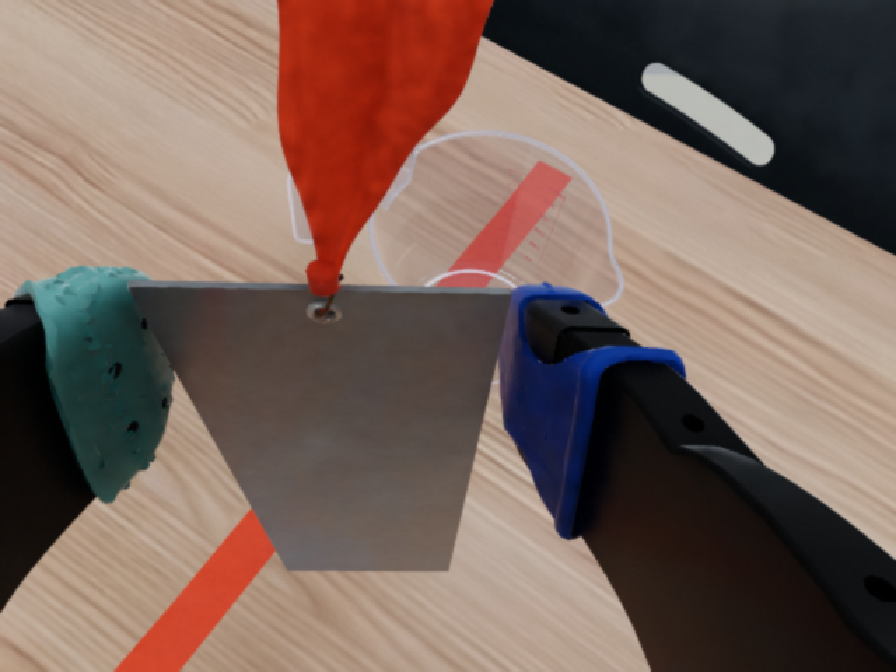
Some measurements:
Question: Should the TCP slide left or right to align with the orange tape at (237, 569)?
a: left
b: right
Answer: a

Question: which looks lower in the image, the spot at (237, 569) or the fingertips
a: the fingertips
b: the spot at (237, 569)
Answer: b

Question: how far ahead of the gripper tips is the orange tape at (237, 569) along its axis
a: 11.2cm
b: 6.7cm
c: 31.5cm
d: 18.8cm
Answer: a

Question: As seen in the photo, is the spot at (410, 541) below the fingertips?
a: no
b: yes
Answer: b

